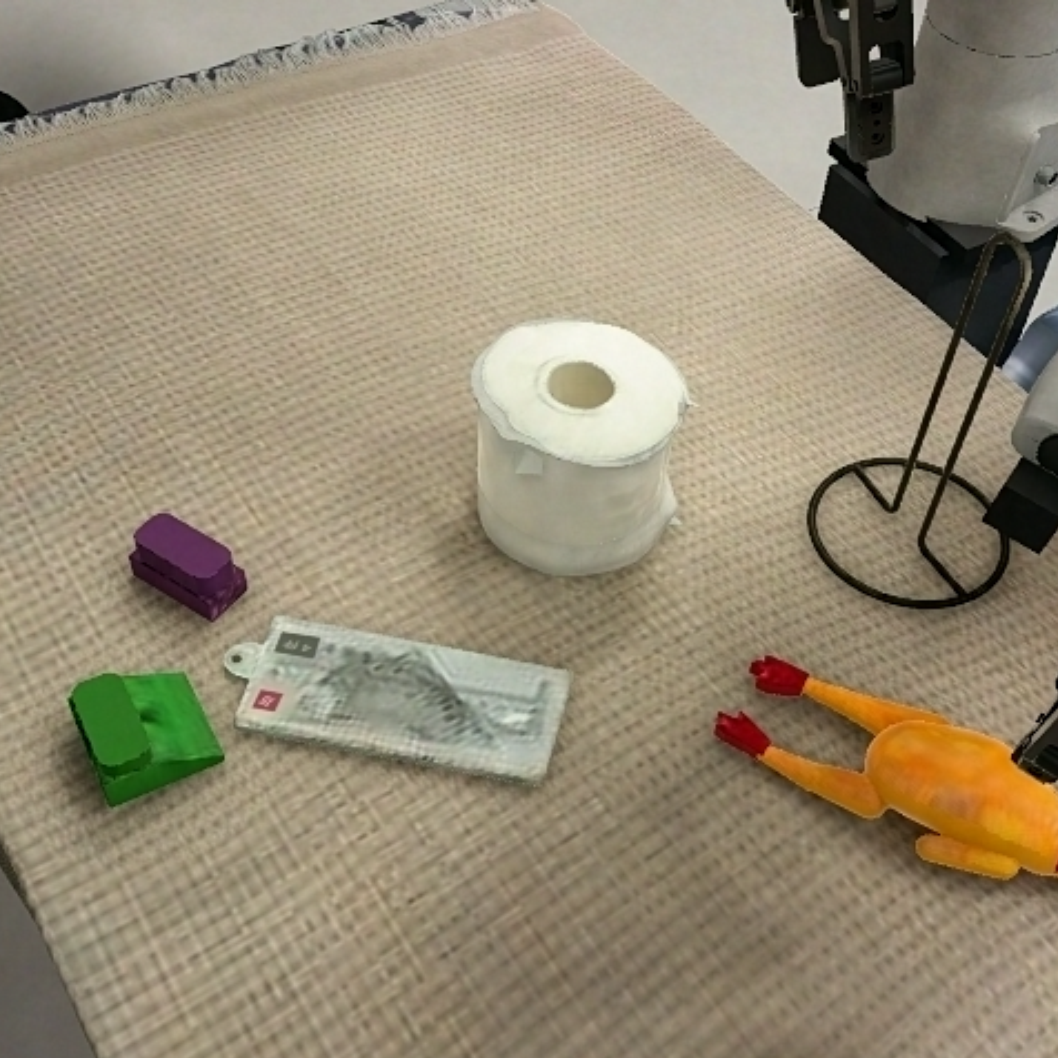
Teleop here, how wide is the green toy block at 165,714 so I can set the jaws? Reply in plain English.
My estimate is 2.6 in.
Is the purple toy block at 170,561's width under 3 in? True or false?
True
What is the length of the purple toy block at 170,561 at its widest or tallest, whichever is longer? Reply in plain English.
About 2.8 in.
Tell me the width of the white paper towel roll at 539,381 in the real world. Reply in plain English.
Around 4.7 in across.
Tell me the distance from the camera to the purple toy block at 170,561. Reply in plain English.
Estimated at 32.6 in.
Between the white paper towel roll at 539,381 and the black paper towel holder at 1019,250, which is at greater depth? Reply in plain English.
I think the white paper towel roll.
